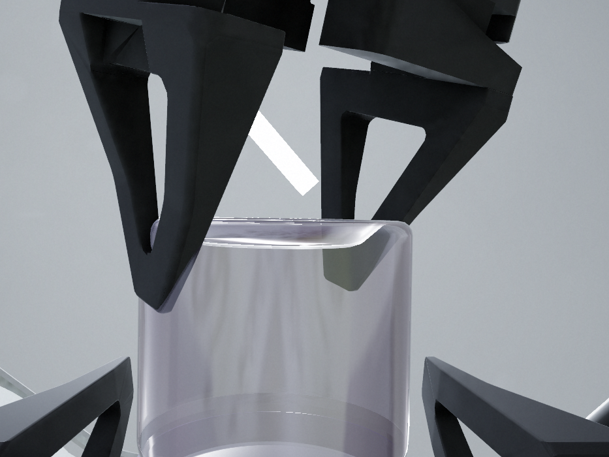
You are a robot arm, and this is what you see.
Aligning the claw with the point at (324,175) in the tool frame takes 1.7 centimeters right and 4.9 centimeters up.
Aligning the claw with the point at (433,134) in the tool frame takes 4.8 centimeters right and 6.9 centimeters up.
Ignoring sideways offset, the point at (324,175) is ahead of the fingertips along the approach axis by 5.2 centimeters.
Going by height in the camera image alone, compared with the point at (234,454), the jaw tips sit higher.
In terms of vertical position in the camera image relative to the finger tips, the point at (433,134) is further up.
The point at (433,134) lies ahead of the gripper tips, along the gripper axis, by 2.6 centimeters.
